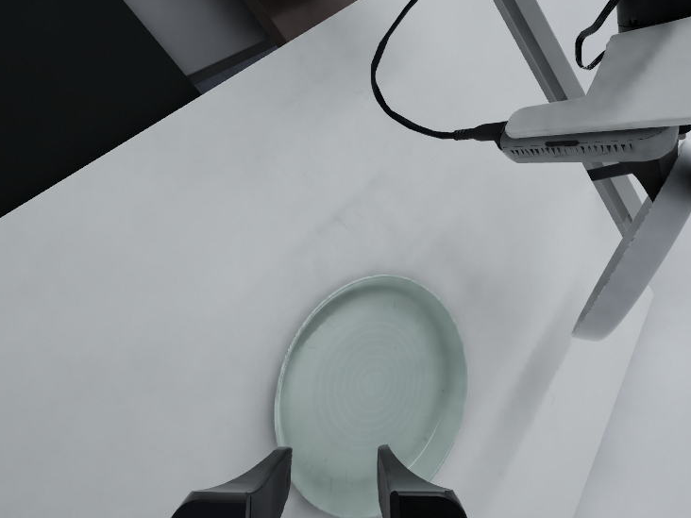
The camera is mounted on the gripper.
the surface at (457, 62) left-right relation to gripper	right
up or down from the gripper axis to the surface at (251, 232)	up
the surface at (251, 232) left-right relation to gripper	left
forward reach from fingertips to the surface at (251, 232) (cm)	8.7
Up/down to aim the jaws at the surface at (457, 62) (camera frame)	up
